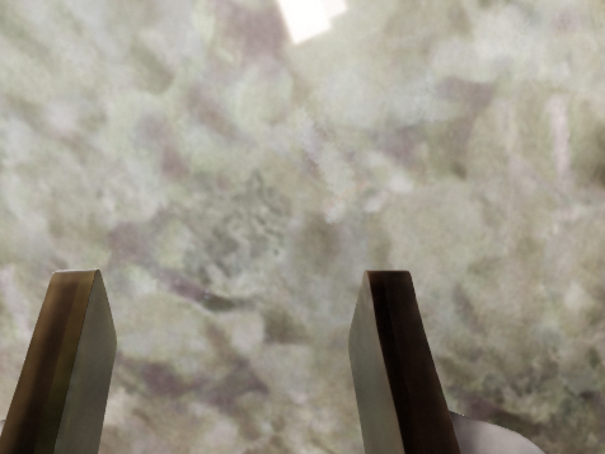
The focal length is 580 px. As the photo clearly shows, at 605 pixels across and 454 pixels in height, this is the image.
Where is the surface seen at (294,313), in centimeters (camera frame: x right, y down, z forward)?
(-0.3, 2.9, 19.6)

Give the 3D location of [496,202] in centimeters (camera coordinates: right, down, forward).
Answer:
(6.3, -0.8, 20.0)

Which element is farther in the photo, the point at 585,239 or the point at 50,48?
the point at 585,239

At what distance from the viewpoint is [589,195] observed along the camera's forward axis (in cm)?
20.6

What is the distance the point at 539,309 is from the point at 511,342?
1.5 centimetres

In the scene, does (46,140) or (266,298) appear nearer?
(46,140)

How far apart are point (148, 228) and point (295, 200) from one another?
48 millimetres

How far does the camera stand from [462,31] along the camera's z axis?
0.601 ft

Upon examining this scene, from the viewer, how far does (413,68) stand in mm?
183

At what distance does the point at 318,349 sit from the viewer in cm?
20.1

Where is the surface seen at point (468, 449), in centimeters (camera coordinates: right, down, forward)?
(2.1, 2.8, 7.6)

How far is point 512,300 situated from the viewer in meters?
0.211

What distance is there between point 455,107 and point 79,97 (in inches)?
4.53

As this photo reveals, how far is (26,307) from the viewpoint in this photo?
0.581 ft

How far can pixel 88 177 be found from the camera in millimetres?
171

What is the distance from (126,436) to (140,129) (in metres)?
0.107

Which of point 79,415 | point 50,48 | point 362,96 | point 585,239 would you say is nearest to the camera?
point 79,415

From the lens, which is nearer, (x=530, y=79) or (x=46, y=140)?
(x=46, y=140)

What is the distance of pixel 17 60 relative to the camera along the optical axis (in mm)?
159

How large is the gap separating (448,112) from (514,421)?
0.119 m

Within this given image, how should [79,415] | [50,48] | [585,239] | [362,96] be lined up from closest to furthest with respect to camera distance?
[79,415]
[50,48]
[362,96]
[585,239]

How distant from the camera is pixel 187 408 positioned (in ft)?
0.648

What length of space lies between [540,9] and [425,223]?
7.2 centimetres
